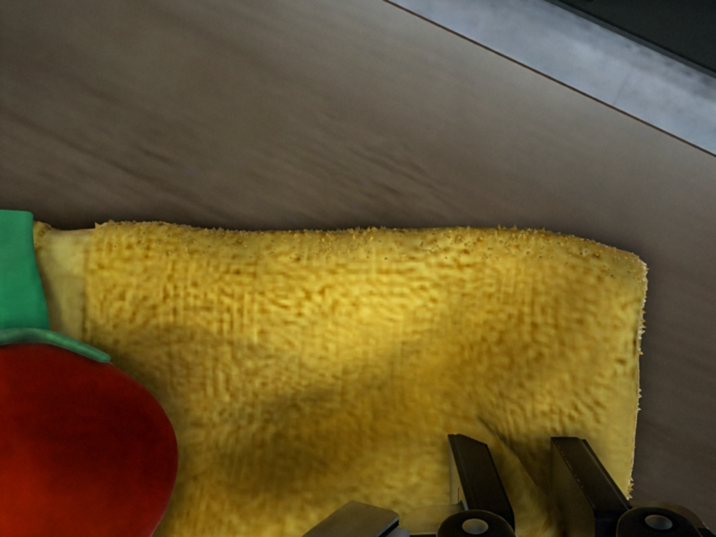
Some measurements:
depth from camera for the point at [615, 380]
6.2 inches from the camera.
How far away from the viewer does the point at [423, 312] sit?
It's about 6.9 inches away.
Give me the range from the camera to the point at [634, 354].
It's 6.3 inches away.
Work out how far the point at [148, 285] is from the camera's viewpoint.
About 6.5 inches.
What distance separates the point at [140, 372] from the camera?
That's 6.8 inches.
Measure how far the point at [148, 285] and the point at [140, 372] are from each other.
Around 0.8 inches.
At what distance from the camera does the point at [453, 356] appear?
Around 6.9 inches.
